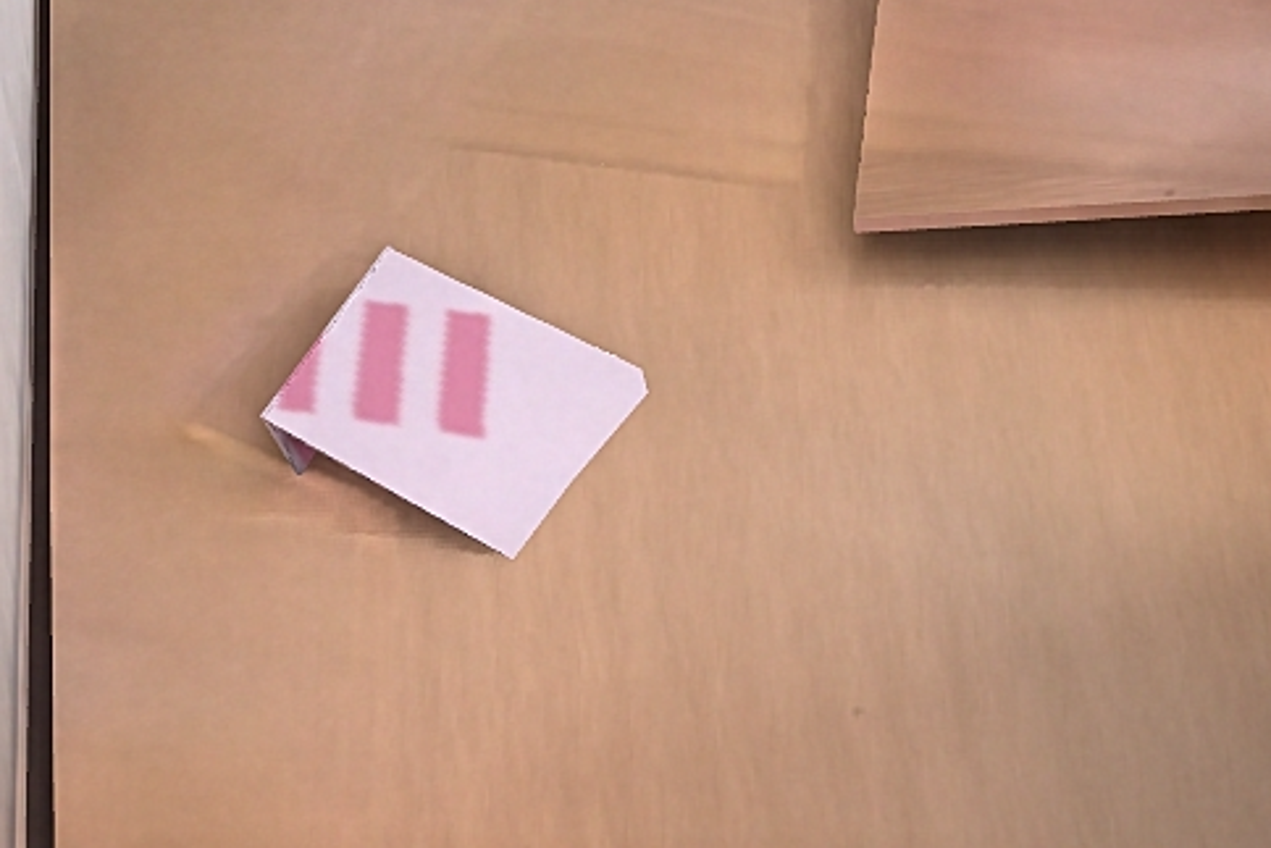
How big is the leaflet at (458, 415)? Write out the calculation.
True size ≈ 8.9 cm
Endpoints: (312, 345), (577, 473)
Size in pixels = √((577 − 312)² + (473 − 345)²) = 294 px
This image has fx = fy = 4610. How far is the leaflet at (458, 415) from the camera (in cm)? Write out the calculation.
Distance from the camera = focal length × true size / size in pixels = 4610 × 8.9 / 294 = 139.6 cm
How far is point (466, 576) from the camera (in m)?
1.315
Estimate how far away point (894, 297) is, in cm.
140.3
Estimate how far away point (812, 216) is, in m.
1.436
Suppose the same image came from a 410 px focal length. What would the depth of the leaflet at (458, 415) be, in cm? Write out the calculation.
Distance from the camera = focal length × true size / size in pixels = 410 × 8.9 / 294 = 12.4 cm
